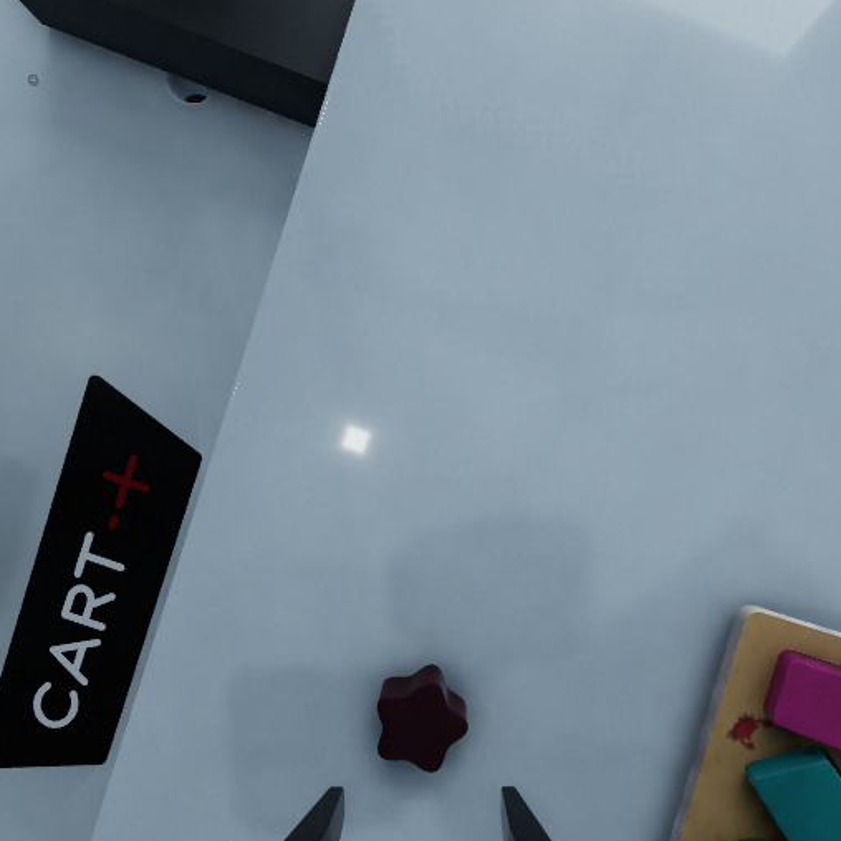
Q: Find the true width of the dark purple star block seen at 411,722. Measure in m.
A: around 0.030 meters
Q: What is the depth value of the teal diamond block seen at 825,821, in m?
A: around 0.124 meters
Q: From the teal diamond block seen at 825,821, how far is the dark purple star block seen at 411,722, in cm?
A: around 13.3 centimeters
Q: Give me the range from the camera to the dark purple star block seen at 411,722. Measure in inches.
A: around 5.4 inches
